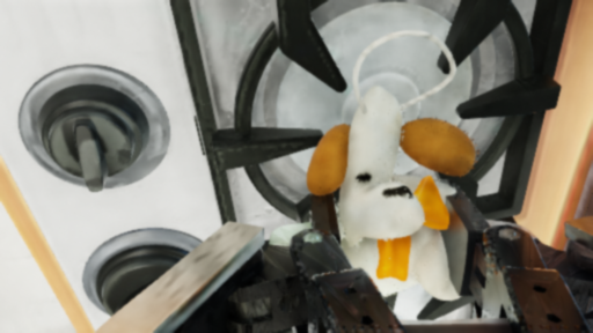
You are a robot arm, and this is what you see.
The true width of the stove knob at column 114, row 123 is 3.5 cm.
From where the picture was taken, the stove knob at column 114, row 123 is about 16.6 cm away.
